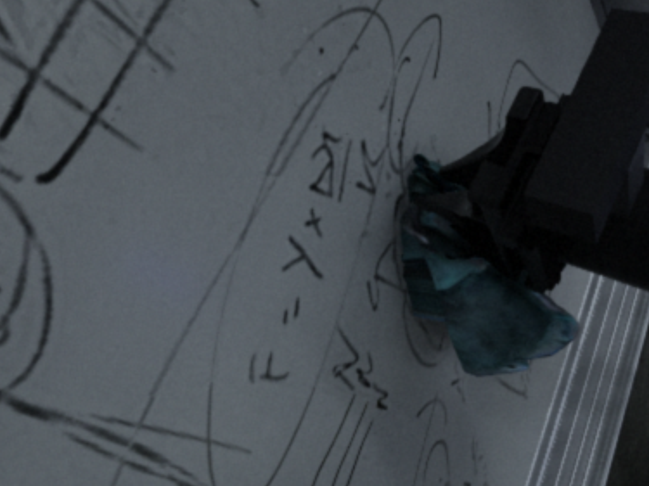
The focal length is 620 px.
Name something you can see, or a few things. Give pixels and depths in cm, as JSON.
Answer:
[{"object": "black marker drawing", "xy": [383, 153], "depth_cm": 39.9}, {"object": "teal cloth", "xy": [487, 319], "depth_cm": 36.5}]

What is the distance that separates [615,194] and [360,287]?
0.202 m

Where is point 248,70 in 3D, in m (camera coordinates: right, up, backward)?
(-0.039, 0.088, -0.307)

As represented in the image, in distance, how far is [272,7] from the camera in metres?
0.311

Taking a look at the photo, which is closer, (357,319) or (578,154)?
(578,154)

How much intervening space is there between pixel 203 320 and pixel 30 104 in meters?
0.132

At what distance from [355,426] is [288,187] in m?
0.179

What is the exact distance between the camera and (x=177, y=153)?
0.286m

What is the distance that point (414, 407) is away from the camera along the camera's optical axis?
0.477 m

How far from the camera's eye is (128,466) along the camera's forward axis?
0.978 ft

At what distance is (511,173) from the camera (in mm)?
278

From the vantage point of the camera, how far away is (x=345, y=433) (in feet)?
1.370

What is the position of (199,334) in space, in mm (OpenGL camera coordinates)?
(-62, -45, -315)

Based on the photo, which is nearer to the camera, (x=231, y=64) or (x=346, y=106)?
(x=231, y=64)

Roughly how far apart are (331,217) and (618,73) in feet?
0.617

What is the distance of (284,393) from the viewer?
36.8 centimetres

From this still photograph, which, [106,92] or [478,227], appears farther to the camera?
[478,227]

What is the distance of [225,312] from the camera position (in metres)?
0.324
